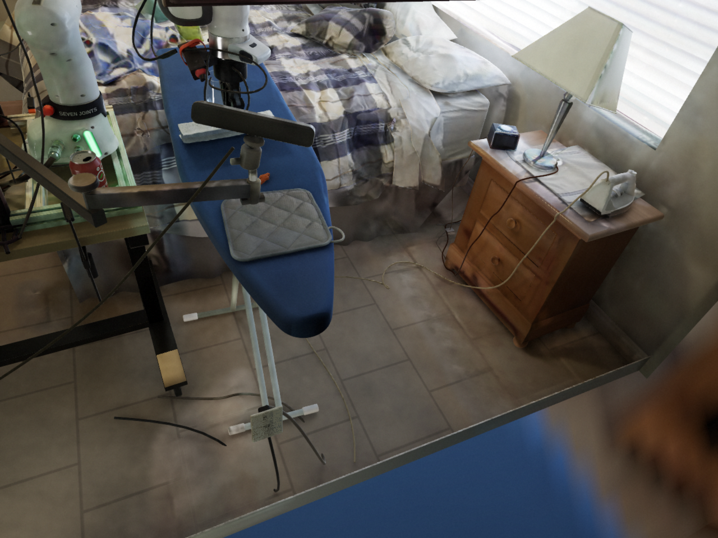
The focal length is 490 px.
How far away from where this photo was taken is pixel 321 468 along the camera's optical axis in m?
1.615

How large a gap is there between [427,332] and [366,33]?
1400mm

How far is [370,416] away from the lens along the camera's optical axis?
5.818 ft

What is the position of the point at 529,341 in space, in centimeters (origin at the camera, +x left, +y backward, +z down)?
(-73.1, -211.2, 31.2)

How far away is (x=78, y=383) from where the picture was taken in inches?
68.51

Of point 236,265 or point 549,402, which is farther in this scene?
point 549,402

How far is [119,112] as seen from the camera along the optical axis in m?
1.699

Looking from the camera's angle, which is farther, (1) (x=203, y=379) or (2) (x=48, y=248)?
(1) (x=203, y=379)

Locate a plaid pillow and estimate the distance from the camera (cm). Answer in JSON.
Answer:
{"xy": [335, 30], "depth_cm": 232.7}

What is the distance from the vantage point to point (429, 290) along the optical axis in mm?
2273

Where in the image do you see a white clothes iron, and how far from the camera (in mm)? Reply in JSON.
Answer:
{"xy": [617, 200], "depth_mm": 1667}

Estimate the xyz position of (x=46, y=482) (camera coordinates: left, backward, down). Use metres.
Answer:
(0.947, -1.492, 0.649)

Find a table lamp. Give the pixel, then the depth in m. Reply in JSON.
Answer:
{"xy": [562, 54], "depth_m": 1.544}

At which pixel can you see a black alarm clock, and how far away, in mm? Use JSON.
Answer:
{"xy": [496, 134], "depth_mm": 1895}

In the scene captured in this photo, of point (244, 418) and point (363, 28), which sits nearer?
point (244, 418)

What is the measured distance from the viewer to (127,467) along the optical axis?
1550 mm

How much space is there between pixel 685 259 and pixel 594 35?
0.868 m

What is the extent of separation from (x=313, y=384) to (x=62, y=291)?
3.684ft

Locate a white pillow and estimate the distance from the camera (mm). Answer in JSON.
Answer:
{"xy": [431, 63], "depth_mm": 2120}

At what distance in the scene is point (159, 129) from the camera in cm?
172.8

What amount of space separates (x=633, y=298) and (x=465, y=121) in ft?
3.403

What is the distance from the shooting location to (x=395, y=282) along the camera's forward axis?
7.500 ft
